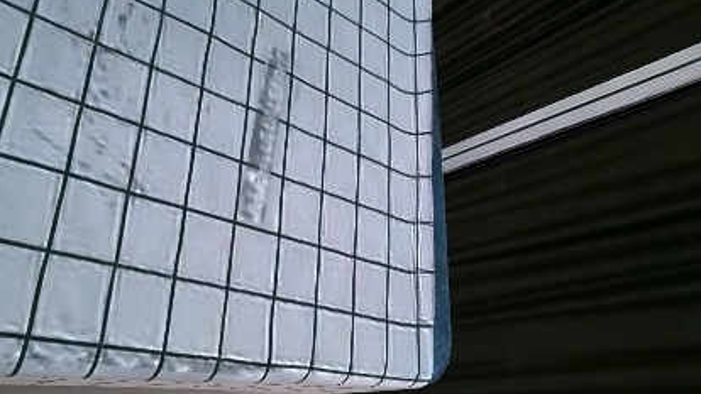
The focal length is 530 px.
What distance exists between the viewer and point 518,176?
80.3cm

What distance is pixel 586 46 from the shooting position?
0.771 metres

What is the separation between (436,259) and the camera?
52.5 centimetres

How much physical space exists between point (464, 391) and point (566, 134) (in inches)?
15.46

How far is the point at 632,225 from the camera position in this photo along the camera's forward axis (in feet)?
2.167

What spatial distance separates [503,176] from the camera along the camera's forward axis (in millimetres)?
822

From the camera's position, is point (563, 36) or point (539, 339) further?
point (563, 36)

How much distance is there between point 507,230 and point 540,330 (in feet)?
0.502

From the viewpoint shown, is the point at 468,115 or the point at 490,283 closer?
the point at 490,283

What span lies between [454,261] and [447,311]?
0.342 meters

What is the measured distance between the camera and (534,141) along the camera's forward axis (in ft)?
2.620

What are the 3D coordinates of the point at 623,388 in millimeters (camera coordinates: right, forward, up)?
(311, 615, -218)

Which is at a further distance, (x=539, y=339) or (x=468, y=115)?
(x=468, y=115)

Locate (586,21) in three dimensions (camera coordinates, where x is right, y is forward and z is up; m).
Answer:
(0.332, 0.777, 0.246)

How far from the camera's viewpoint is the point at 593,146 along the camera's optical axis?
728mm

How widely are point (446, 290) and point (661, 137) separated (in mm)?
354

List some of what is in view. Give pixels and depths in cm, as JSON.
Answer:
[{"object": "thin grey strip", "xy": [259, 153], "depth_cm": 40.8}]

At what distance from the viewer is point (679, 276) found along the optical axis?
1.990 feet
